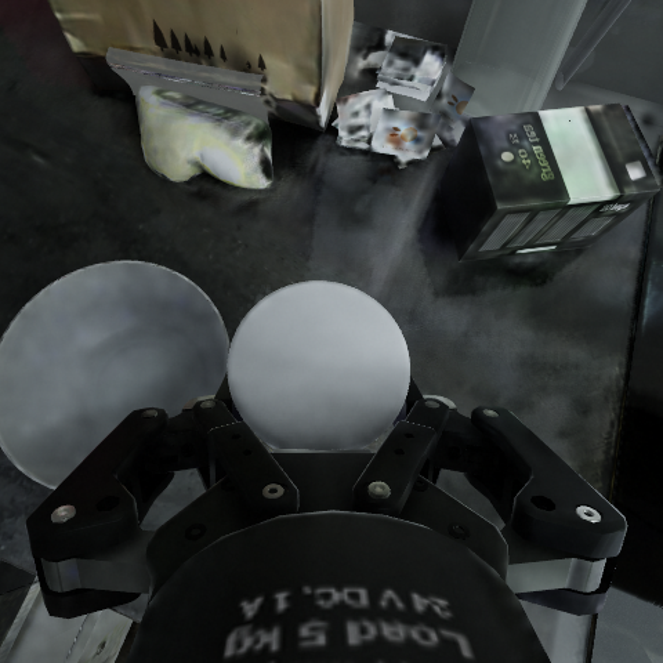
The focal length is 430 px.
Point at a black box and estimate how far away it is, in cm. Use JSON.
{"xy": [572, 191], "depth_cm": 33.3}
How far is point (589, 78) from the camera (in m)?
0.48
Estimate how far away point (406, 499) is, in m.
0.11
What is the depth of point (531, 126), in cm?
35.3
